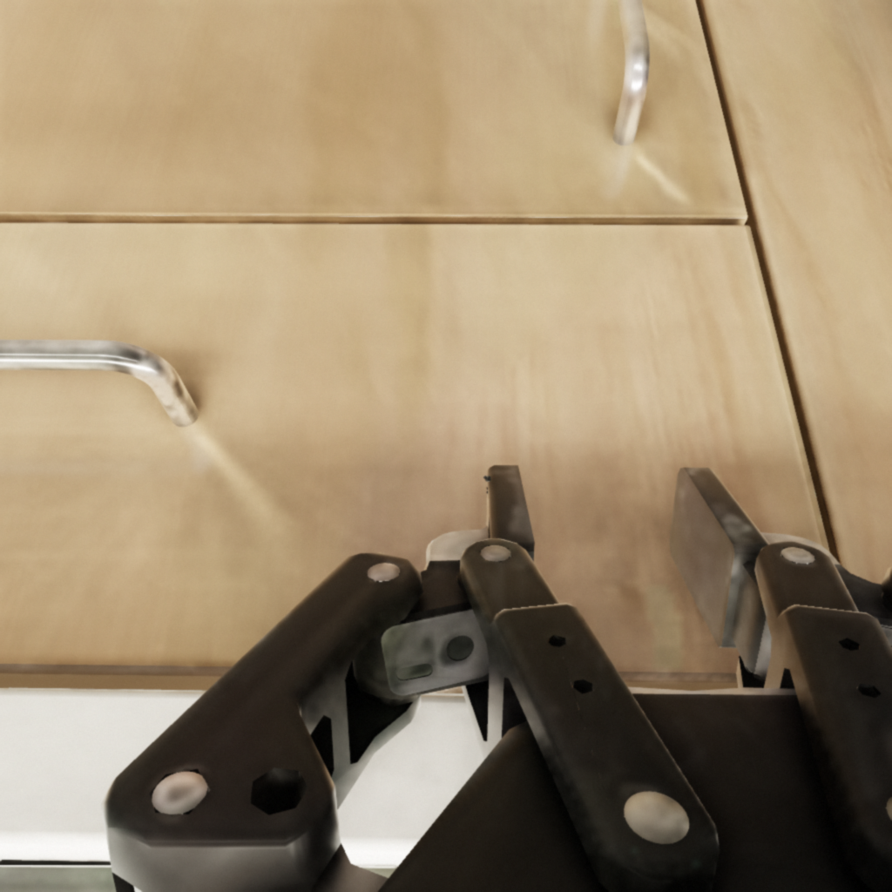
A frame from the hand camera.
Along the direction of approach, how far does the point at <669, 222> lie ahead of the tips? No need to be exact. Reply in plain English.
It's 5 inches.
how much left or right till im lined up with the point at <84, 374>
No need to be exact. Reply in plain English.
6 inches to the left to line up with the point at <84, 374>.
Side offset from my fingertips to the point at <816, 166>? No need to be exact. Reply in plain English.
4 inches to the right, more or less.
Looking at the image, is the point at <669, 222> situated on the gripper's left or right? Reply in plain English.
Looks like right.
How far is it, along the gripper's heading, from the fingertips to the point at <816, 166>? No need to be exact. Reply in plain English.
It's 5 inches.
With 4 inches more along my pointing direction, would I still be short of the point at <84, 374>? (Y/N)
N
